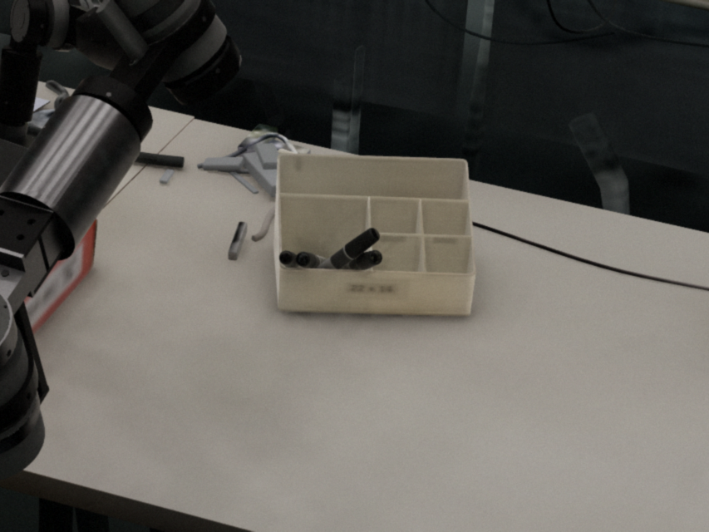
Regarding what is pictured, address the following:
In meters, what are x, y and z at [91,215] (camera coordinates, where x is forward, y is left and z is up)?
(2.386, 0.233, 0.044)

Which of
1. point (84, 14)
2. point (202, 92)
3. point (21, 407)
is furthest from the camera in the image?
point (84, 14)

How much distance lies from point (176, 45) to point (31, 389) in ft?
1.204

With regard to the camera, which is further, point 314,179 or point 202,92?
point 314,179

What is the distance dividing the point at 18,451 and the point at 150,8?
0.428 metres

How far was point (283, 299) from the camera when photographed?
3058mm

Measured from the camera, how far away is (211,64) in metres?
2.523

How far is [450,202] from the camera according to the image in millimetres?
3123

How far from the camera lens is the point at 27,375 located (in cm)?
233.9

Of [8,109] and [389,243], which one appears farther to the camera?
[389,243]

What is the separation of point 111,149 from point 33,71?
0.446 metres

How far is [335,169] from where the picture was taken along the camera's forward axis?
3159 millimetres

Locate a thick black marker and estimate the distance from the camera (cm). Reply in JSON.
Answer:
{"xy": [336, 261], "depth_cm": 303.9}

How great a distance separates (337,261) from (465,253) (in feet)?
0.523

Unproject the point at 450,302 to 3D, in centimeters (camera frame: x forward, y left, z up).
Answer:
(307.3, -10.9, -4.1)

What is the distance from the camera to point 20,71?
2815 mm

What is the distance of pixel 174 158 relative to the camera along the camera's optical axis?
335.7 cm

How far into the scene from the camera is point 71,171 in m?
2.372
